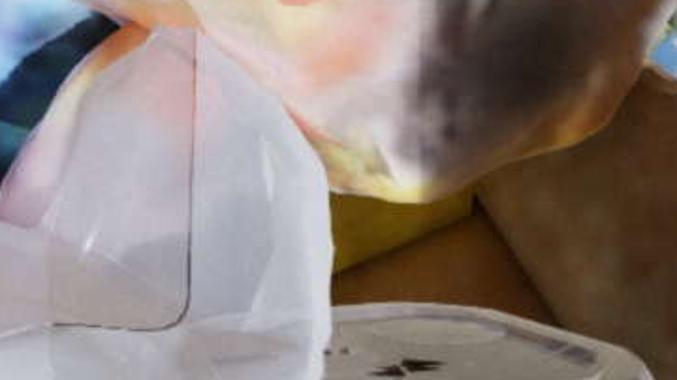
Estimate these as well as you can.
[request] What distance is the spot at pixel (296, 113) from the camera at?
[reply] 13.7 centimeters
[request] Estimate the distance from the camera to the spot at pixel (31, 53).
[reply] 17.7 centimeters
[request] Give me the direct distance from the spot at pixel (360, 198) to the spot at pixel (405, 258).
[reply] 5.7 centimeters
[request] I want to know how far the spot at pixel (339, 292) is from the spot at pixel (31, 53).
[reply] 17.6 centimeters
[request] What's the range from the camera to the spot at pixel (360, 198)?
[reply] 27.0 centimeters
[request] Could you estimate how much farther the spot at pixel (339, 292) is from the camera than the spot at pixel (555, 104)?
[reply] 16.3 centimeters
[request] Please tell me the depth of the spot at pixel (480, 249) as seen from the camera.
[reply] 31.1 centimeters
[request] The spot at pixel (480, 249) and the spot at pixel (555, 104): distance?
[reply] 17.4 centimeters
